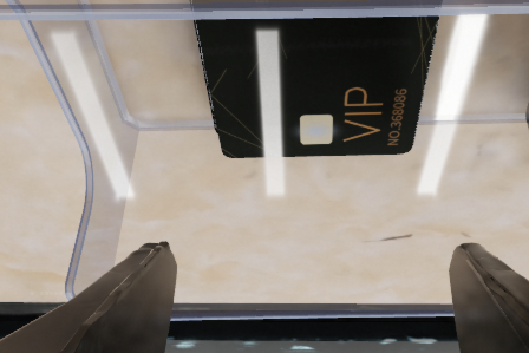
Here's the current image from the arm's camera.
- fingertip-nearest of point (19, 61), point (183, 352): Point (19, 61).
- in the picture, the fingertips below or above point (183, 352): Above.
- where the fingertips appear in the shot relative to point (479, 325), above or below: Above.
